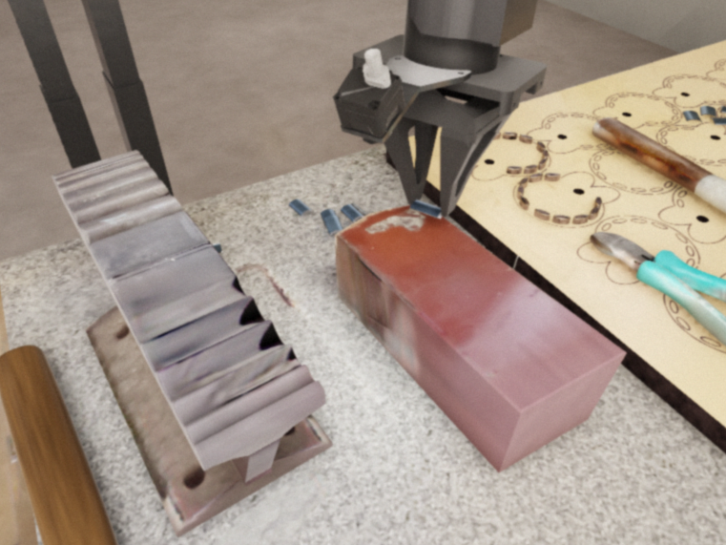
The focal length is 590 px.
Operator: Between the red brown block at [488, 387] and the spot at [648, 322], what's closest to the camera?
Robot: the red brown block at [488, 387]
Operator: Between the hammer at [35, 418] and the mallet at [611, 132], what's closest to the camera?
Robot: the hammer
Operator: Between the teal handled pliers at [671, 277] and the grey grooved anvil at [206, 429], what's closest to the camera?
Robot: the grey grooved anvil
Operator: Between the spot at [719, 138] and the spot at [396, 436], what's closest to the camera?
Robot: the spot at [396, 436]
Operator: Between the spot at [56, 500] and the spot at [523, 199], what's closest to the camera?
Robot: the spot at [56, 500]
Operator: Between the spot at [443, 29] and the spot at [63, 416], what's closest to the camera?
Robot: the spot at [443, 29]
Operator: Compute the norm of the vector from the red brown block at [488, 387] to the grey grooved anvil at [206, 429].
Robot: 15.4 cm
